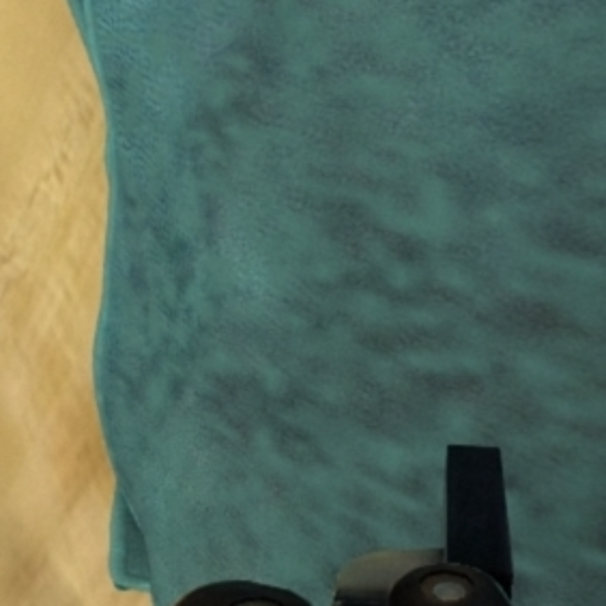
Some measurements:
* **camera range to point (65, 585):** 378 millimetres
* **camera range to point (385, 589):** 128 millimetres
* **camera range to point (138, 596):** 348 millimetres
* **camera range to point (69, 263):** 346 millimetres
* **camera range to point (26, 136):** 352 millimetres
* **camera range to point (41, 108):** 344 millimetres
